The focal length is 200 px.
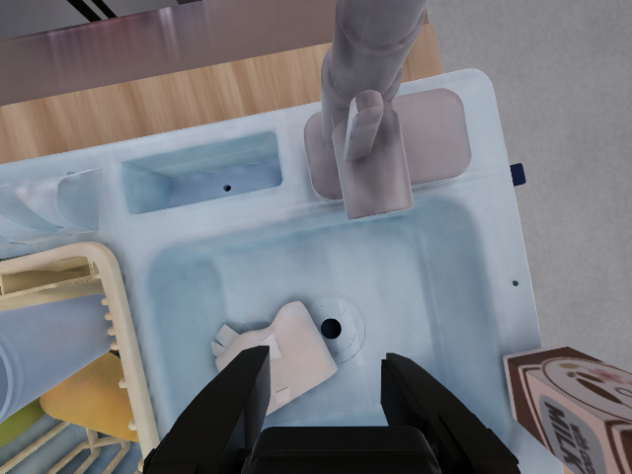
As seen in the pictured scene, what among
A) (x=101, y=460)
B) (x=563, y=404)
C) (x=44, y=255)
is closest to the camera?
(x=563, y=404)

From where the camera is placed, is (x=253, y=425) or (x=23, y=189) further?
(x=23, y=189)

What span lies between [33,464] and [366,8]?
32.8 cm

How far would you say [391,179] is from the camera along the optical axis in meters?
0.07

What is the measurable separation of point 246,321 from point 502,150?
0.22 m

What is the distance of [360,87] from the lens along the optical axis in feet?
0.20

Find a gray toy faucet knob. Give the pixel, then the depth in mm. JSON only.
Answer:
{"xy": [372, 156], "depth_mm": 67}

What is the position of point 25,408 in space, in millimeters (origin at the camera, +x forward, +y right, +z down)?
(133, -189, 112)

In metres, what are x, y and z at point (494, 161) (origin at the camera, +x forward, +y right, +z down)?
(0.120, 0.105, -0.045)

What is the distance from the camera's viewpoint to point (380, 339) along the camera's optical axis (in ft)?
0.58

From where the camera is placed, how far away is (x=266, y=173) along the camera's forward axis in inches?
6.20

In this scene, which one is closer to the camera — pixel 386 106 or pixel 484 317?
pixel 386 106

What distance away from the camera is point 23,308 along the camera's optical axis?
100 millimetres

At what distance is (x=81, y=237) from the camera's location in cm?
12.2

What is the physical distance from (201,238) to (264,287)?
0.07 metres

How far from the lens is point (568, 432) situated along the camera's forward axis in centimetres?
9.2

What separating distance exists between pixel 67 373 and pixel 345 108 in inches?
7.10

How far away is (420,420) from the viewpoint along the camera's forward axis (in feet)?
0.20
